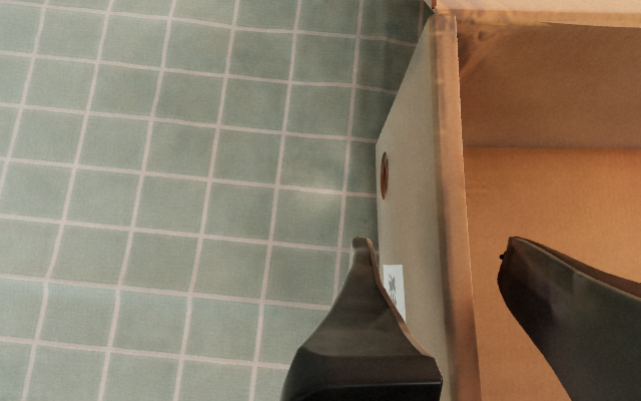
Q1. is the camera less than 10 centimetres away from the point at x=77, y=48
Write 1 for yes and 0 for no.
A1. 0

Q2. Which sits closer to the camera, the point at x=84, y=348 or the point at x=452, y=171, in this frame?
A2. The point at x=452, y=171

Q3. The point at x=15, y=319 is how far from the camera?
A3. 21.7 centimetres

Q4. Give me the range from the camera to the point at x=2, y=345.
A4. 21.4 centimetres

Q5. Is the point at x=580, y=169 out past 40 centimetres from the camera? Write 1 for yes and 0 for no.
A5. 0

